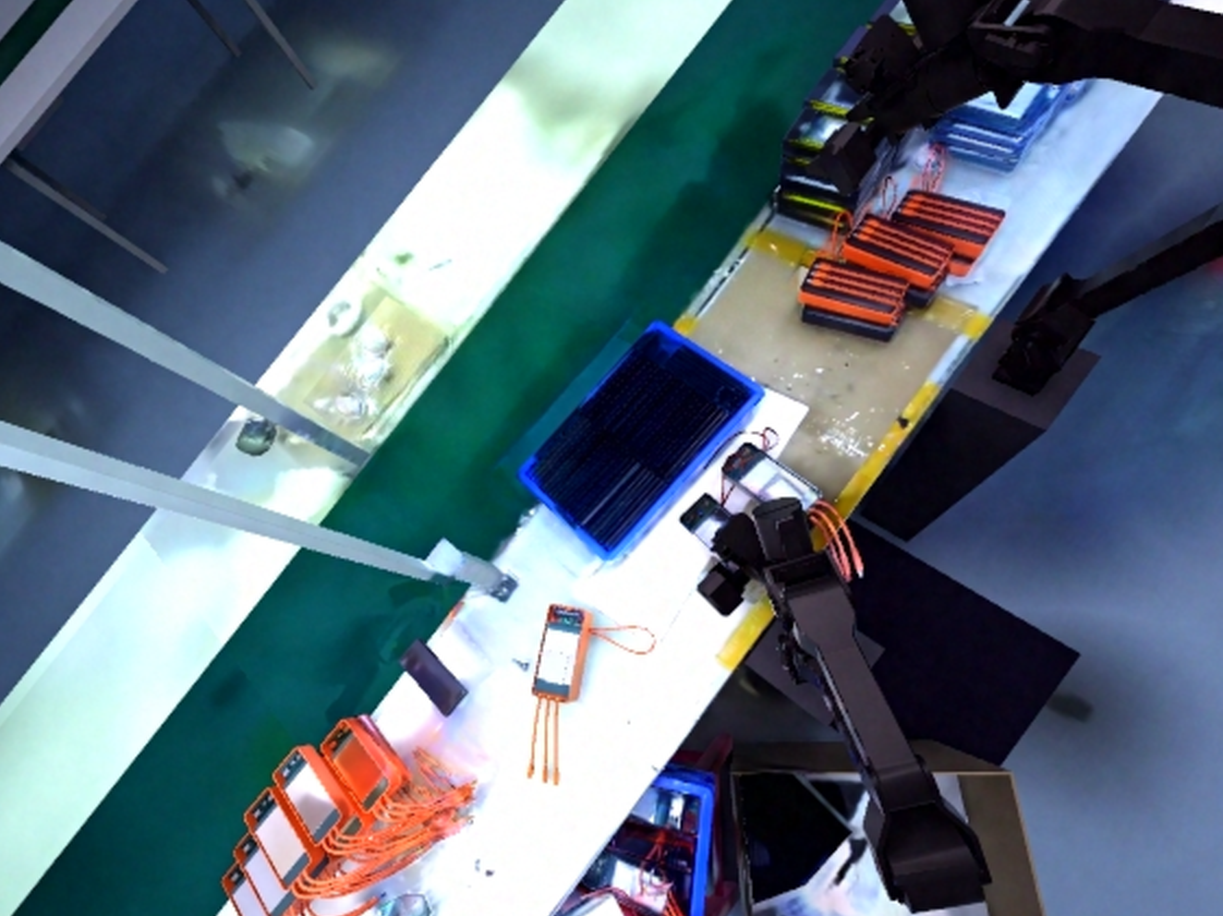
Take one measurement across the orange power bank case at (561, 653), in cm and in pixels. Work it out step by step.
Physical size ≈ 15.1 cm
Edge pixels: (553, 701), (571, 606)
Size in the image = √((571 - 553)² + (701 - 606)²) = 97 px
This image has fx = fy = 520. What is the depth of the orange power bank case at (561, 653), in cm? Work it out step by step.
Distance = focal length × physical size / size in the image = 520 × 15.1 / 97 = 80.9 cm
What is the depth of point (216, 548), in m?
1.181
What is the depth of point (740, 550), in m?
0.692
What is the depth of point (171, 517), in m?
1.252
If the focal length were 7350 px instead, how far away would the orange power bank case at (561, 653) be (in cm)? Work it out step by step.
Distance = focal length × physical size / size in the image = 7350 × 15.1 / 97 = 1144.2 cm
